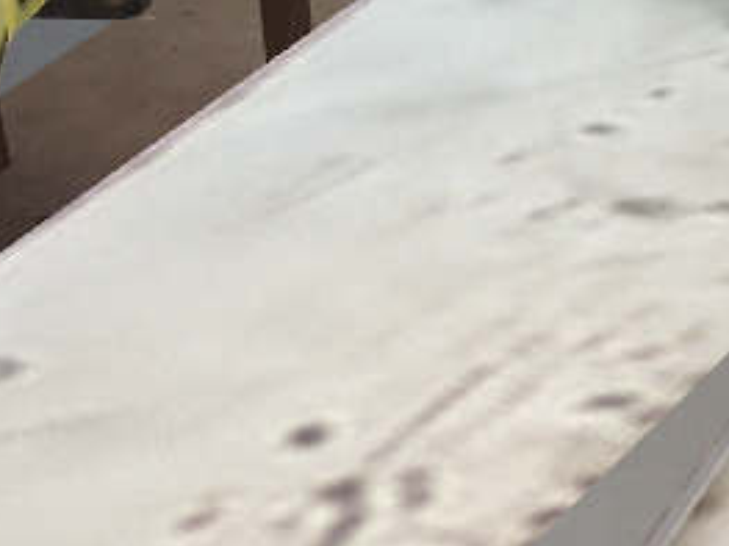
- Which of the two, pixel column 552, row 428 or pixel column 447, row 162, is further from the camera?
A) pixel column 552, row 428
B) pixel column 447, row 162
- B)
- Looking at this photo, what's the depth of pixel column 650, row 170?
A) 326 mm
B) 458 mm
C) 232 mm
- C)
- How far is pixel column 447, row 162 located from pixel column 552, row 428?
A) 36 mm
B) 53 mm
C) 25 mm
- B)
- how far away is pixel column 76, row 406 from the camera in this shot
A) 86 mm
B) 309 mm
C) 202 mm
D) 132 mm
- C)
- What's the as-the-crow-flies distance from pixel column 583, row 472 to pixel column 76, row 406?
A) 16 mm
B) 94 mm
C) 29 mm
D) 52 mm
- D)
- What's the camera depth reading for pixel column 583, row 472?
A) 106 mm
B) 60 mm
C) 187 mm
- C)
